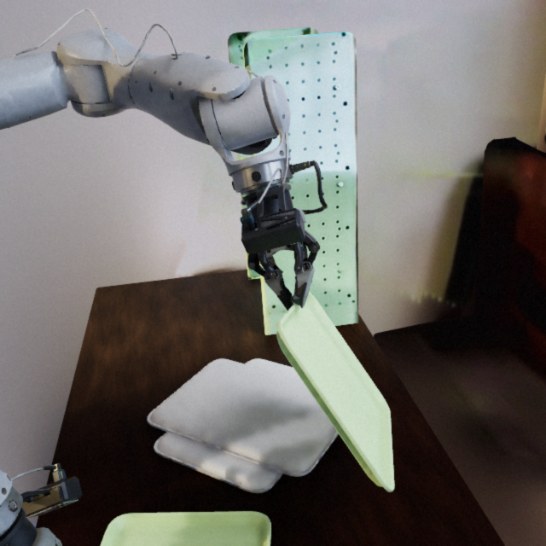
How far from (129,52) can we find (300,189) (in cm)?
41.7

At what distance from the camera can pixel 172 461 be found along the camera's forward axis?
94.7cm

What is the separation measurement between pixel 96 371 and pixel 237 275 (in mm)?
490

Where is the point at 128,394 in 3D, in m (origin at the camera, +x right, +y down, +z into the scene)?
(-0.262, 0.220, 1.119)

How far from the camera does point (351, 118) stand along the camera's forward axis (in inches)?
44.73

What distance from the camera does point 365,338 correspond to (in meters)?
1.250

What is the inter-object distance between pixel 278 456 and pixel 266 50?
26.50 inches

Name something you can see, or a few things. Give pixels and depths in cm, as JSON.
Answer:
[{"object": "white tray", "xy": [192, 459], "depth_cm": 93.1}, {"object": "green tray", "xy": [301, 343], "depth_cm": 74.5}]

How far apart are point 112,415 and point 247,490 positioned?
0.314 metres

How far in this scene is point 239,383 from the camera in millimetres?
1075

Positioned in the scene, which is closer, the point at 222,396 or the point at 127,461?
the point at 127,461

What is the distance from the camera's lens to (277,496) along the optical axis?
2.843ft

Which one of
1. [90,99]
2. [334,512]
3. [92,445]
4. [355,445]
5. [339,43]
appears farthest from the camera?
[339,43]

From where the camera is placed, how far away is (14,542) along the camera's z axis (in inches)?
24.93

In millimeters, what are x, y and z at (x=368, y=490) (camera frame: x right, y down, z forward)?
(135, 304, 866)

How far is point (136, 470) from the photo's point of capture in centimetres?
93.3

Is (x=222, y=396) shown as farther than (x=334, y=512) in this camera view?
Yes

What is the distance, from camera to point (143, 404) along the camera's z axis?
108.7 centimetres
